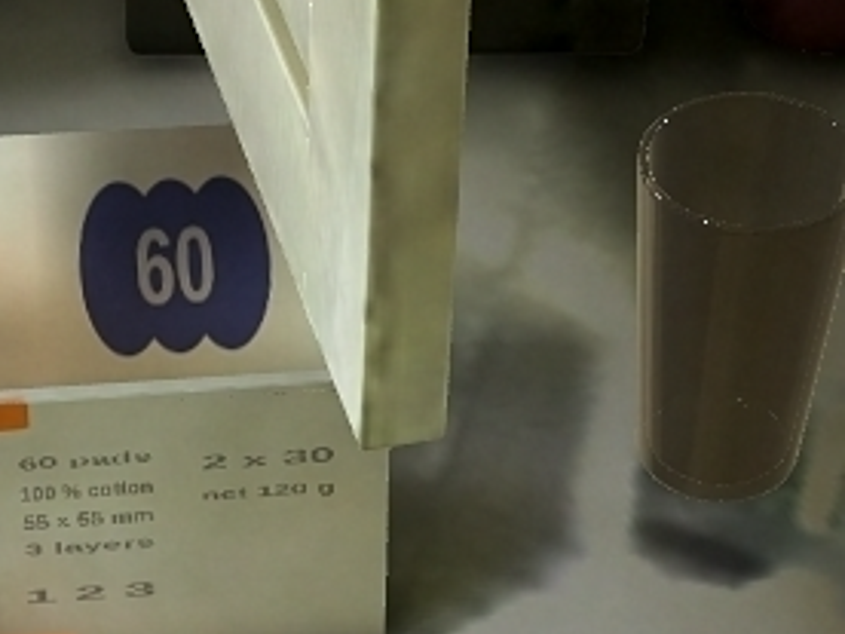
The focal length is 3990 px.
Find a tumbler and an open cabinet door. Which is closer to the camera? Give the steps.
Tumbler: pixel (751, 185), depth: about 133.3 cm
Open cabinet door: pixel (384, 117), depth: about 83.4 cm
Depths: 83.4 < 133.3
Answer: open cabinet door
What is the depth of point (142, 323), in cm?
125.1
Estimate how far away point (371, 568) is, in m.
1.300
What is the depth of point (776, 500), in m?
1.361
